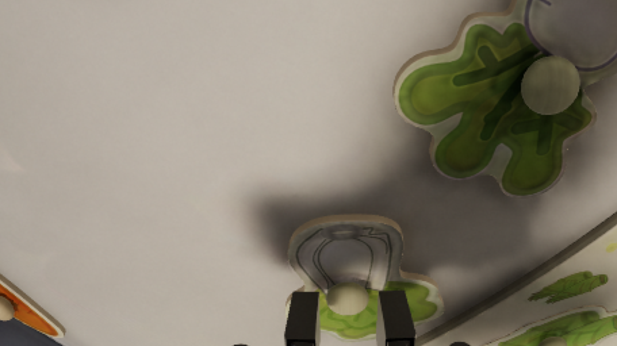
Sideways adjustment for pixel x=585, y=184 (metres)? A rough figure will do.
right 0.07 m
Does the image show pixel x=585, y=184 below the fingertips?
no
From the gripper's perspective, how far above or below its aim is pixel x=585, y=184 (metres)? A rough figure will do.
up 0.04 m
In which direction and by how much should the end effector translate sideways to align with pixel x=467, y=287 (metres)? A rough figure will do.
right 0.04 m
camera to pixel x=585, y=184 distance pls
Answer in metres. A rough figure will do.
approximately 0.13 m
